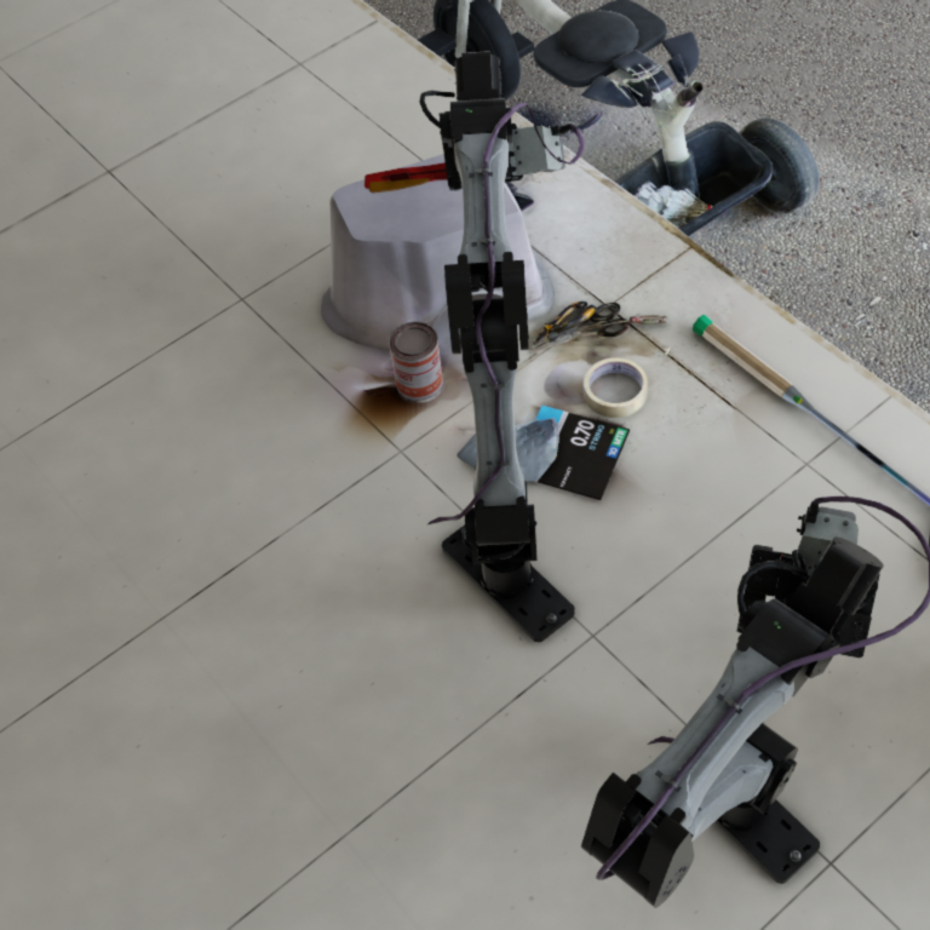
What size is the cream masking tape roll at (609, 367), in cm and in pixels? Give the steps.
Physical size ≈ 9.0 cm
Edge pixels: (583, 387), (647, 387)
Size in the image = 647 - 583 = 64 px
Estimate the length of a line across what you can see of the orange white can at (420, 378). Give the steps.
Physical size ≈ 6.7 cm
Edge pixels: (396, 382), (441, 375)
Size in the image = √((441 - 396)² + (382 - 375)²) = 46 px
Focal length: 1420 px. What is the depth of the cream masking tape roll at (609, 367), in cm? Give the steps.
Depth = focal length × physical size / size in the image = 1420 × 9.0 / 64 = 199.7 cm
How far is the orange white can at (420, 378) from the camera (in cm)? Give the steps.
Depth = focal length × physical size / size in the image = 1420 × 6.7 / 46 = 206.8 cm
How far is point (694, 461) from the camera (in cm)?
196.6
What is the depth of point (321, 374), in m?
2.099
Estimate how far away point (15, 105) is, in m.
2.505
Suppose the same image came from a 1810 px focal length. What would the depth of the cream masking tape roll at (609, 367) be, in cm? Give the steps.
Depth = focal length × physical size / size in the image = 1810 × 9.0 / 64 = 254.5 cm
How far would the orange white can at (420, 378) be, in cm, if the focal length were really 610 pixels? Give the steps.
Depth = focal length × physical size / size in the image = 610 × 6.7 / 46 = 88.8 cm
